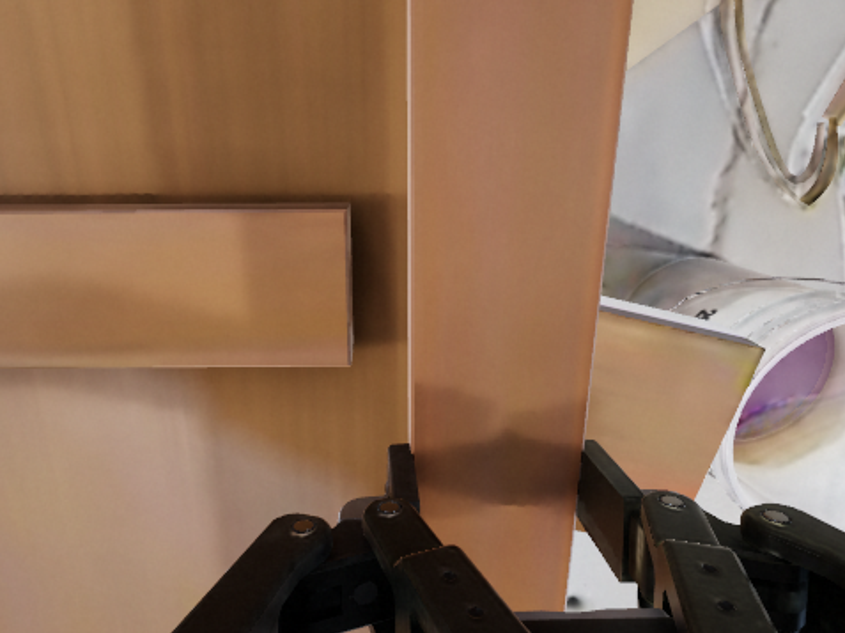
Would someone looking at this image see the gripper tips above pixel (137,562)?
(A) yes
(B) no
A

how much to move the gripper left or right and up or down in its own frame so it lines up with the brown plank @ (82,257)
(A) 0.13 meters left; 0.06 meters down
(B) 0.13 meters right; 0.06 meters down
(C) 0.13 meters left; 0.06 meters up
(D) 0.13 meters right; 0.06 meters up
C

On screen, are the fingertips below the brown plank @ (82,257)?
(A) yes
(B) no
A

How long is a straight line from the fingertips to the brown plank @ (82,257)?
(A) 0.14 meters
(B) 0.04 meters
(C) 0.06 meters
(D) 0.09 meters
A

